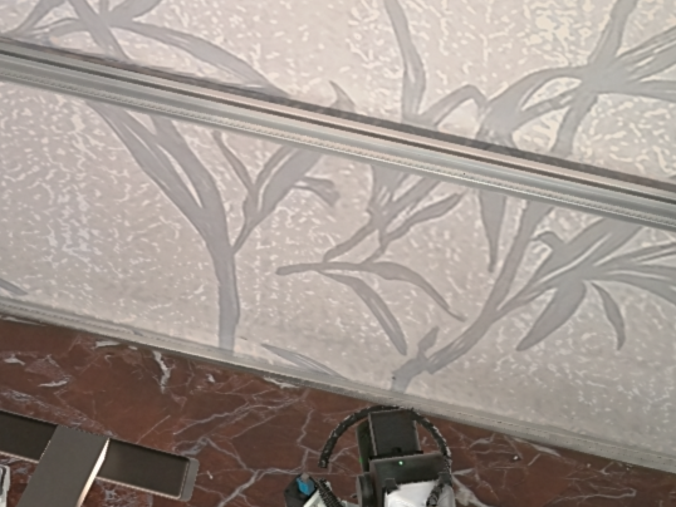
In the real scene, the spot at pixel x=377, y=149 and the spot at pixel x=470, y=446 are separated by 0.41 m, point to point.
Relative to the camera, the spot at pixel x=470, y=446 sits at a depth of 3.56 m.
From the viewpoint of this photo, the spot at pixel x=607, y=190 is 3.27 m away.
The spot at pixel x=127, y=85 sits 3.37 m from the camera.
